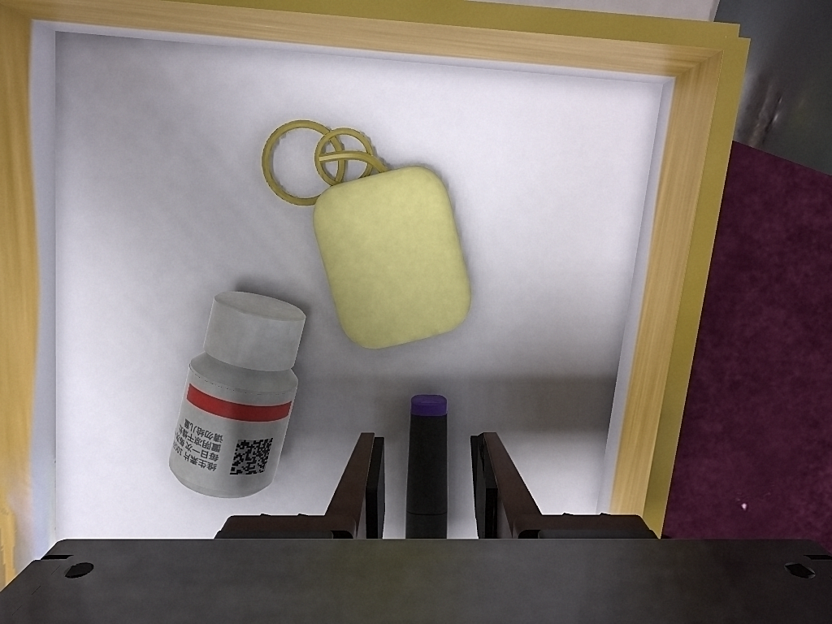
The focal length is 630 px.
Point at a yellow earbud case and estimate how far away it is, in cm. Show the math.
Pixel: (377, 279)
Endpoints: (327, 128), (434, 335)
Apparent size = √((434 − 327)² + (335 − 128)²) = 233 px
True size ≈ 7.8 cm
Distance = focal length × true size ÷ apparent size = 630 × 7.8 ÷ 233 = 21.1 cm
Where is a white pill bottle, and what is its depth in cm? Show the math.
Pixel: (240, 418)
Endpoints: (217, 497), (245, 368)
Apparent size = √((245 − 217)² + (497 − 368)²) = 132 px
True size ≈ 4.3 cm
Distance = focal length × true size ÷ apparent size = 630 × 4.3 ÷ 132 = 20.5 cm
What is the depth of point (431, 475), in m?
0.224
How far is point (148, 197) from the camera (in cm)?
22.0
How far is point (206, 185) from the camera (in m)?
0.219
